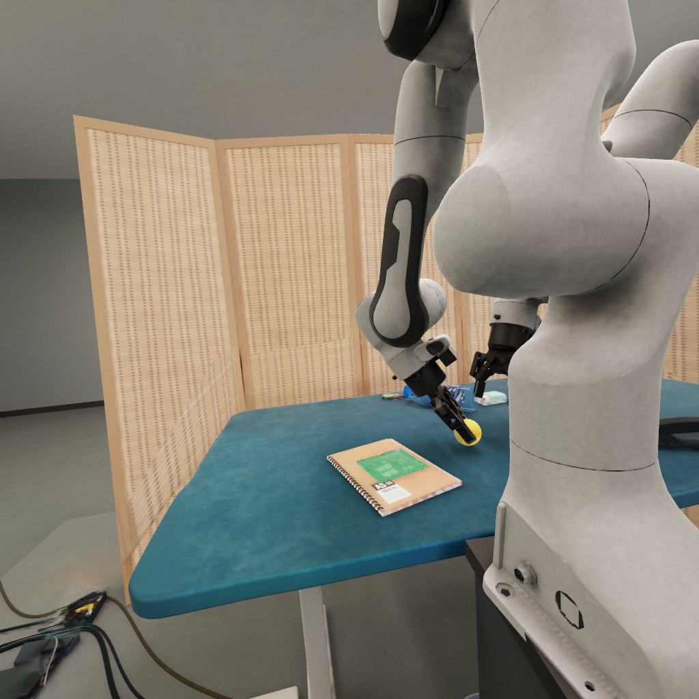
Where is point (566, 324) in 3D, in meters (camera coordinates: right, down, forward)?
(0.200, -0.023, 0.284)

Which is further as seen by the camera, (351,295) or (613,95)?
(351,295)

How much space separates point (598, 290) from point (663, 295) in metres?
0.039

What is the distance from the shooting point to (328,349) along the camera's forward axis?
1.335m

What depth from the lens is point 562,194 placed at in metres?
0.201

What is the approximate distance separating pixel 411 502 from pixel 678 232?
0.417 meters

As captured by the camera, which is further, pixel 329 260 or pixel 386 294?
pixel 329 260

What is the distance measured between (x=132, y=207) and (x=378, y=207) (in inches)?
36.43

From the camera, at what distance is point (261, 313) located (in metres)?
1.304

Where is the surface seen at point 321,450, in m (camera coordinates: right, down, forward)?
(-0.062, 0.221, 0.670)

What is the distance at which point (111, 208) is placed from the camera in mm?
1076

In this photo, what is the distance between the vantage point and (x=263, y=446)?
716 millimetres

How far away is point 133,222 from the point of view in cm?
110.6

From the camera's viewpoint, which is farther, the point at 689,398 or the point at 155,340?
the point at 155,340

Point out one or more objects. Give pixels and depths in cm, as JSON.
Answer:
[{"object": "tan spiral notebook", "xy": [400, 487], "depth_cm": 49.3}, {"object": "green square packet", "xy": [396, 466], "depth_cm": 55.3}]

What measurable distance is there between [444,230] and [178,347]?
1202 millimetres

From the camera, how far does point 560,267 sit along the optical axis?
21.9cm

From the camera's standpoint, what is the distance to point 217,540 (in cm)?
41.5
